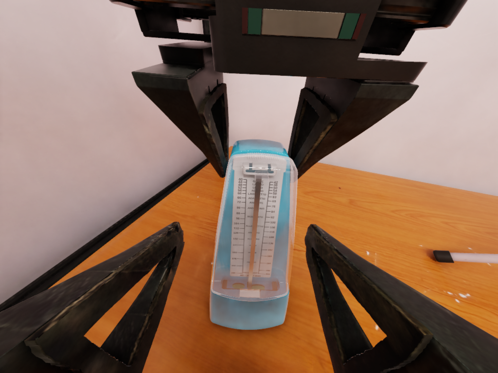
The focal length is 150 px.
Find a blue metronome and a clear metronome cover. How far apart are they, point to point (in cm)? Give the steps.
Blue metronome: pixel (234, 313), depth ≈ 15.2 cm
Clear metronome cover: pixel (250, 255), depth ≈ 10.6 cm
Offset in the image plane ≈ 8.3 cm
Depth offset = 15.2 − 10.6 = 4.6 cm
Total distance = √(offset in the image plane² + depth offset²) = √(8.3² + 4.6²) = 9.5 cm
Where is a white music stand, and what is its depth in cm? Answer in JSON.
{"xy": [468, 257], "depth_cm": 22.5}
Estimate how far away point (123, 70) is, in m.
0.283
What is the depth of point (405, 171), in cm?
47.7
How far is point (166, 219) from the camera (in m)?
0.295
